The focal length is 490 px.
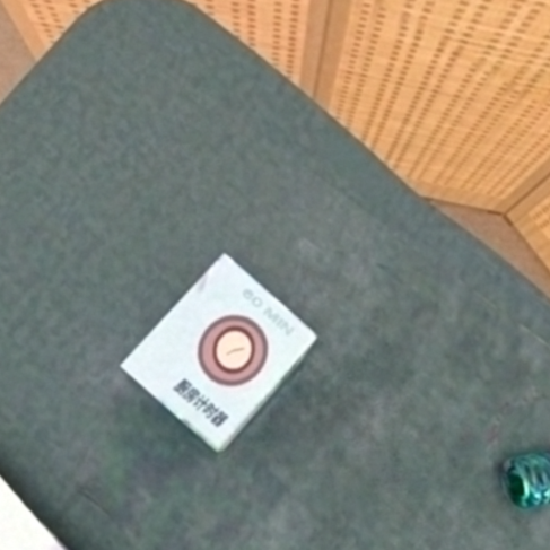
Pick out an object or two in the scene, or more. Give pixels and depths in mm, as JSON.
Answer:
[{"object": "light blue box", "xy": [221, 380], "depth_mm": 265}]

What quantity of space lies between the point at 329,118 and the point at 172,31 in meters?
0.134

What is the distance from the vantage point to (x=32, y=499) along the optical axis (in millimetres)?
301

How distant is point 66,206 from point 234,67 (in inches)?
6.43

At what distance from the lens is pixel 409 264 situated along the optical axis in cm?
36.9

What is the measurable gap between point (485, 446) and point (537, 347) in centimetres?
8.4

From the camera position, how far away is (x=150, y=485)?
0.307m

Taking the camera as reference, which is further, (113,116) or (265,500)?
(113,116)

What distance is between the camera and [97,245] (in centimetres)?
36.1

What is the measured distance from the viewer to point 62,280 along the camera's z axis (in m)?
0.352

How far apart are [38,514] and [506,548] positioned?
323mm

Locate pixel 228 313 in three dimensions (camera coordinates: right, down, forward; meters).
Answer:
(-0.026, 0.024, 0.278)

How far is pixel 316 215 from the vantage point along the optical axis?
37.8 centimetres

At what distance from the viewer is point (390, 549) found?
30.0cm

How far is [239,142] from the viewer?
39.3cm

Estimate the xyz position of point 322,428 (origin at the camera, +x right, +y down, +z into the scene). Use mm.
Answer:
(33, 109, 326)
